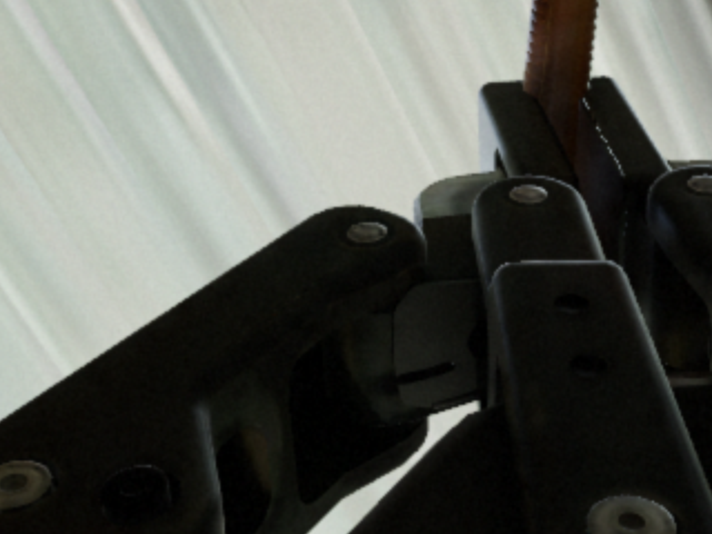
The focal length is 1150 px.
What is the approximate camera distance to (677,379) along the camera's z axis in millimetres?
100

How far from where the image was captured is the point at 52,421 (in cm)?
9.2

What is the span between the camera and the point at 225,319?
4.16 inches

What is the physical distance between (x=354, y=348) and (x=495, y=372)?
0.068 feet

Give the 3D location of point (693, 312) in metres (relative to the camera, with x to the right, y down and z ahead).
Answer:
(0.037, 0.005, 0.127)

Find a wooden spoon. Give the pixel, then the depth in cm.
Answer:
(546,70), 15.2 cm

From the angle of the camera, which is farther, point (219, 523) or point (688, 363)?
point (688, 363)

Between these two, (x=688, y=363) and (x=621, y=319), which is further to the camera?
(x=688, y=363)

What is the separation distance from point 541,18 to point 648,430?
80mm

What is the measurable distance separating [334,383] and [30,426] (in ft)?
0.133

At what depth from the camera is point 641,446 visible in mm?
80

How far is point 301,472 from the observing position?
4.79 inches

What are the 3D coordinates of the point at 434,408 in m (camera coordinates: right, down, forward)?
(0.009, 0.015, 0.124)

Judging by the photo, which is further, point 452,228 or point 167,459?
point 452,228

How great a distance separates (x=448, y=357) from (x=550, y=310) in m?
0.028

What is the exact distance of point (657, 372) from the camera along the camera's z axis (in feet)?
0.287

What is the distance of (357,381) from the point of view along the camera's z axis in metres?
0.122

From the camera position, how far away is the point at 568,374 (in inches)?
3.44
